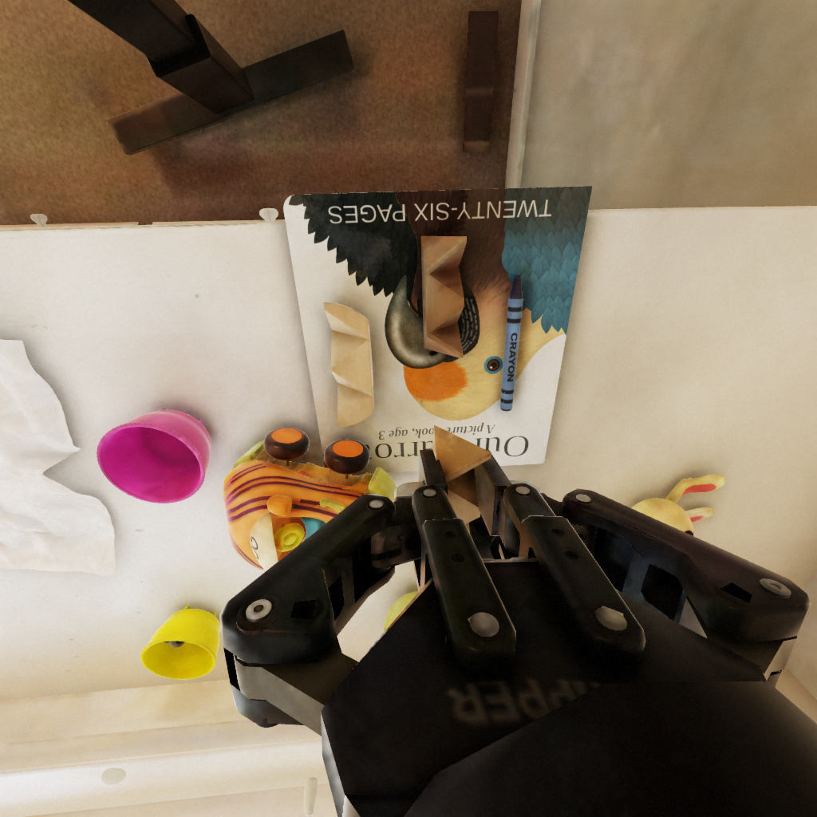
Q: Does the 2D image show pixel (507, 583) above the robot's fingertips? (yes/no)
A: No.
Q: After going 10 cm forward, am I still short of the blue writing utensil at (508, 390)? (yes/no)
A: no
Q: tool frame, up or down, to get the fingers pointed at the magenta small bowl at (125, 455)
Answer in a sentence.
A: It's down in the gripper's frame.
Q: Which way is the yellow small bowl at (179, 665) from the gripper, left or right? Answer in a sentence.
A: That's left.
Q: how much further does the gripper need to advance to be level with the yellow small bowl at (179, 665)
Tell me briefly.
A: 11.3 cm along the approach axis.
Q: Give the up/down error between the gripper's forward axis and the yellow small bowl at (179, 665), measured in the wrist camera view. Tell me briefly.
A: Target offset 24.5 cm down.
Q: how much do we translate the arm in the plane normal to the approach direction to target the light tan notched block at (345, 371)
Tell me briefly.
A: Roughly 5.3 cm left and 3.7 cm up.
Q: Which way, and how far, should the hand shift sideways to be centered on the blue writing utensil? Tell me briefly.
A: Close to 4.9 cm right.
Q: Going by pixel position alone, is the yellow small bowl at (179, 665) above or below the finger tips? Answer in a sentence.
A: In the picture, the yellow small bowl at (179, 665) is below the finger tips.
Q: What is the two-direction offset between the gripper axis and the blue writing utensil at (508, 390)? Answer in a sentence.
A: It's 4.9 cm right and 1.9 cm up in the gripper's frame.
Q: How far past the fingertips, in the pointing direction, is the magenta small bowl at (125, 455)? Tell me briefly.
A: About 7.7 cm, forward only.
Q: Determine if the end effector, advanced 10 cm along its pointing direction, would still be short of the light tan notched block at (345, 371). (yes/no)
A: no
